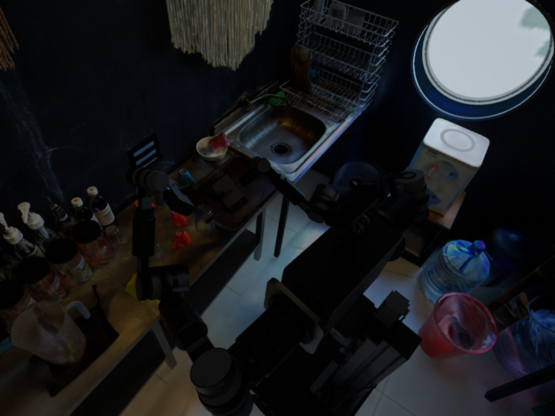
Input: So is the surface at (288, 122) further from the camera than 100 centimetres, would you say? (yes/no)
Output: Yes.
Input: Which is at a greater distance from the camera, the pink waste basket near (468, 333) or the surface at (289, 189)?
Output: The pink waste basket near (468, 333).
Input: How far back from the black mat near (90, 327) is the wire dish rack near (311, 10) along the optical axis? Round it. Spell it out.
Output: Sixty-three centimetres.
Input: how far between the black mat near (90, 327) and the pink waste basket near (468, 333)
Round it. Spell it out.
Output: One hundred seventy-seven centimetres.
